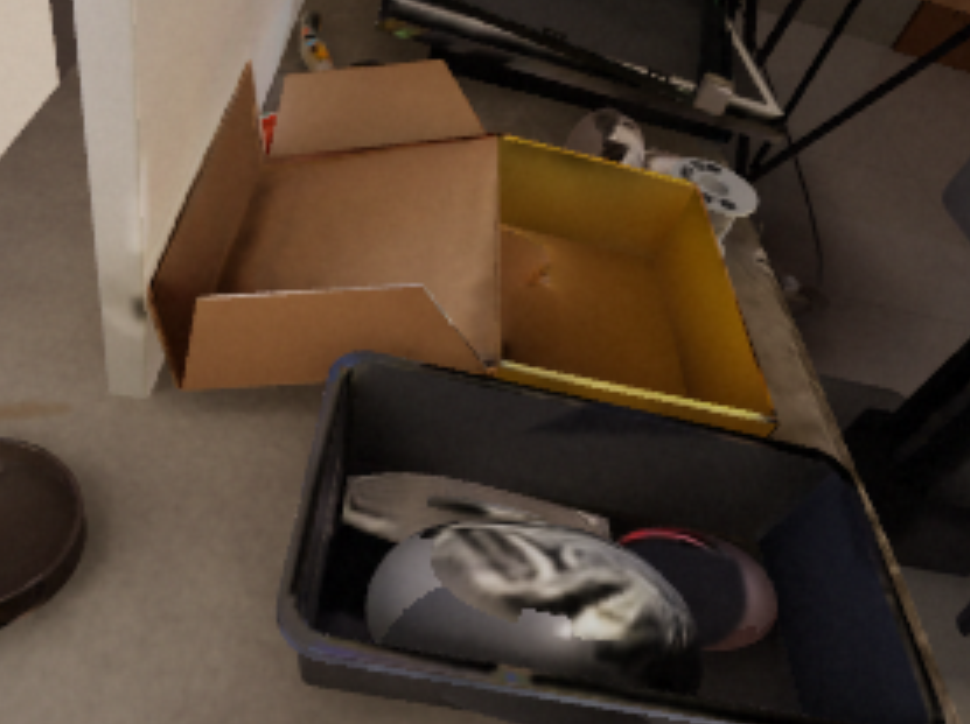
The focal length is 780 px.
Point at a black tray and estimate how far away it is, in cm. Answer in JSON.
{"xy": [877, 680], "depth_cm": 26.0}
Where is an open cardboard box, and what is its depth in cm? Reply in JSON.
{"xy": [285, 229], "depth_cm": 37.9}
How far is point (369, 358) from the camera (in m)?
0.282
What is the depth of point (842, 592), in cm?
28.5
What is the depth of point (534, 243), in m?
0.450
